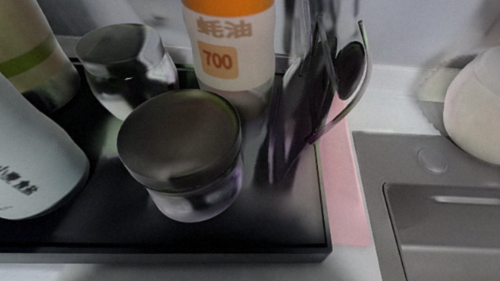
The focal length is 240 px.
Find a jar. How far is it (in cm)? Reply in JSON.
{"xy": [172, 130], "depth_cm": 15.4}
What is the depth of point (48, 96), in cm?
23.7
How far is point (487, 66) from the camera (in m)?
0.24
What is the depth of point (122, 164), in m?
0.22
